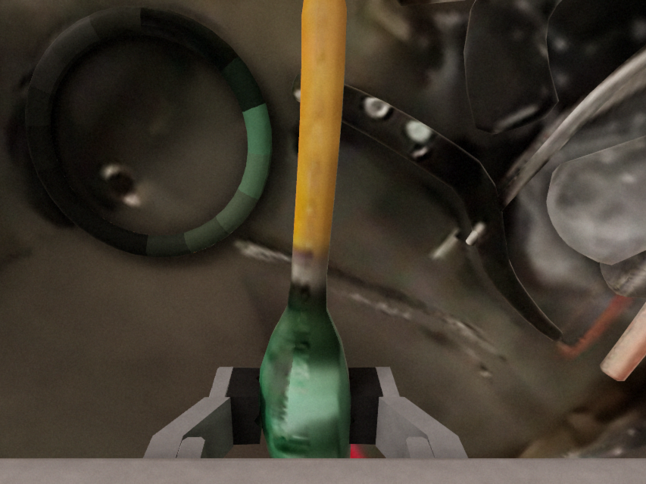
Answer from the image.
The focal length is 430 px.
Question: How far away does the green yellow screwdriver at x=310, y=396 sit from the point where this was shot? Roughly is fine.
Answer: about 12 centimetres

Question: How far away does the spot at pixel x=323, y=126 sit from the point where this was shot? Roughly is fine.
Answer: about 10 centimetres

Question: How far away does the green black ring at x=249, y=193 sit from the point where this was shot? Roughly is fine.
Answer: about 18 centimetres

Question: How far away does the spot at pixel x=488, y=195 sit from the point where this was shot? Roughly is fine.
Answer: about 16 centimetres

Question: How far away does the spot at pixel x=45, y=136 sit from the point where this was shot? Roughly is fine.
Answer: about 17 centimetres

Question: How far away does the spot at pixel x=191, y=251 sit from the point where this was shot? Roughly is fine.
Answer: about 19 centimetres

